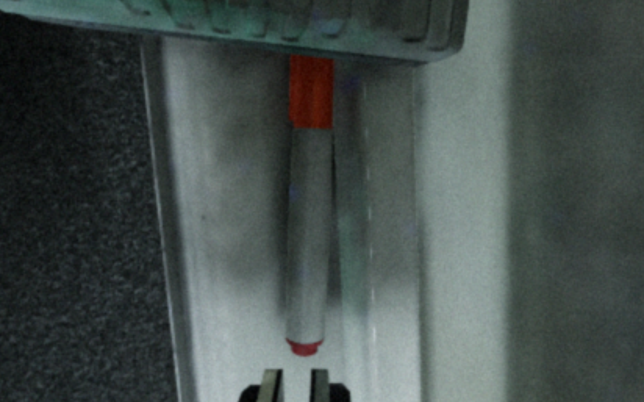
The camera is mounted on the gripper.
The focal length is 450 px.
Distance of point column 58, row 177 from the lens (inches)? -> About 29.1 in.
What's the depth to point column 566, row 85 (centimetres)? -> About 42.2 cm.
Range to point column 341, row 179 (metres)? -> About 0.194 m.
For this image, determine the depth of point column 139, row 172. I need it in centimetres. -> About 78.3 cm.
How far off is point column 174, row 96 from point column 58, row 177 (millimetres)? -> About 685 mm.
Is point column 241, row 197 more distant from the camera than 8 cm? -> Yes.
